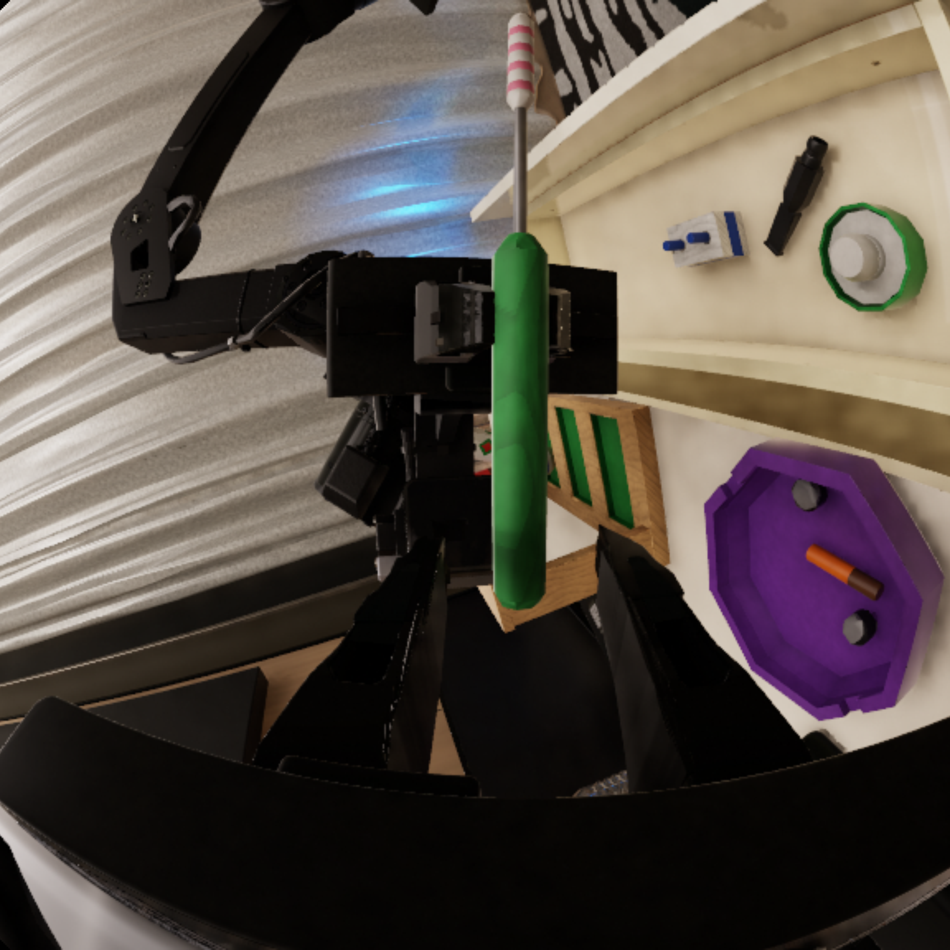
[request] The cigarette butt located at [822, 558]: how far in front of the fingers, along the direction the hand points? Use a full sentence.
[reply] Along the gripper's pointing direction, the cigarette butt located at [822, 558] lies ahead of the fingertips by 2.6 in.
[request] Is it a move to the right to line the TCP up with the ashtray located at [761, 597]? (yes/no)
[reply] yes
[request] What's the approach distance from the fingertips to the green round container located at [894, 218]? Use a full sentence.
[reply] The gripper's remaining advance to be level with the green round container located at [894, 218] is 5.0 in.
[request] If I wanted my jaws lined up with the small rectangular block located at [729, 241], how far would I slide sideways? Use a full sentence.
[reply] The lateral shift required before the jaws line up with the small rectangular block located at [729, 241] is 6.2 in right.
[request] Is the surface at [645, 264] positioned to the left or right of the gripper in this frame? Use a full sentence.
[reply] In this image, the surface at [645, 264] sits on the gripper's right.
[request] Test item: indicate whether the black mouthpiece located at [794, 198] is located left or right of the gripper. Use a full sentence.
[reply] To center on the black mouthpiece located at [794, 198], the arm must translate right.
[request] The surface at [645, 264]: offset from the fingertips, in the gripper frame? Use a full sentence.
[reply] Measured from the fingertips in the end effector's frame, the surface at [645, 264] lies 5.1 in right, 2.9 in up and 16.1 in forward.
